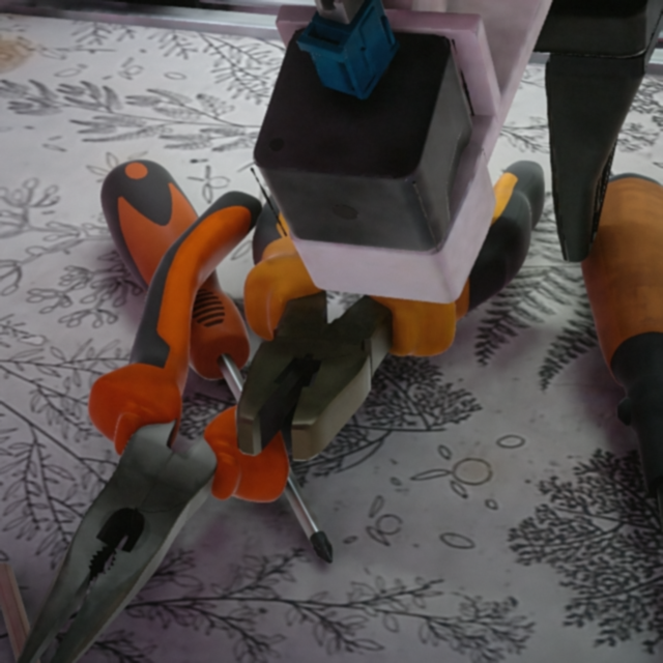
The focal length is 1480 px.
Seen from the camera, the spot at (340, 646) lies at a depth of 31.5 cm.
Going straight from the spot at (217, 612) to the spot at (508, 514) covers 7.0 cm.
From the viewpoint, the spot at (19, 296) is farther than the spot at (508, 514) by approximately 8.1 cm.
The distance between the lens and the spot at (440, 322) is 35.6 cm.
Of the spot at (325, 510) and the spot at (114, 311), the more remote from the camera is the spot at (114, 311).
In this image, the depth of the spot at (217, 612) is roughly 32.5 cm.
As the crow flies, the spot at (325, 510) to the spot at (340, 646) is 4.1 cm.
